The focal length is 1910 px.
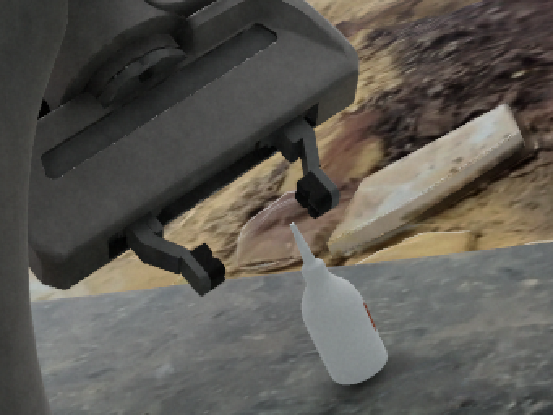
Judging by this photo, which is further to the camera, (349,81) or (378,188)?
(378,188)

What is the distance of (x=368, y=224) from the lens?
1325mm

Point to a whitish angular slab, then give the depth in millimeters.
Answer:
(417, 174), 1356 millimeters

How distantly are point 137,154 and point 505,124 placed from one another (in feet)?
1.559

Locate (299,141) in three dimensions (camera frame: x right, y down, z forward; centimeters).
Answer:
(1.2, -3.3, 97.0)

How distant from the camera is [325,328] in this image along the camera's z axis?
917mm

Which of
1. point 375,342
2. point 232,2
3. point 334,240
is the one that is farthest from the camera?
point 334,240

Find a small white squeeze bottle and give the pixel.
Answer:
[325,294]

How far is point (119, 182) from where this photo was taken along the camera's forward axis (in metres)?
0.942

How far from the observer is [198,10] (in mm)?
992

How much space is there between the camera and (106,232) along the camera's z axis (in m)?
0.931

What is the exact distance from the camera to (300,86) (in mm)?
974

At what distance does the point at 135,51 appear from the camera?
965 mm

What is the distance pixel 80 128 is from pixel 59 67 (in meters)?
0.033

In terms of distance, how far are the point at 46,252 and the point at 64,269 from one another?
1.3cm

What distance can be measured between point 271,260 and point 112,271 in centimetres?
11.7

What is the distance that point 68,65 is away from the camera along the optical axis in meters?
0.958

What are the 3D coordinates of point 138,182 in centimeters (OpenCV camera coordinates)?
(-6.8, -1.2, 94.3)
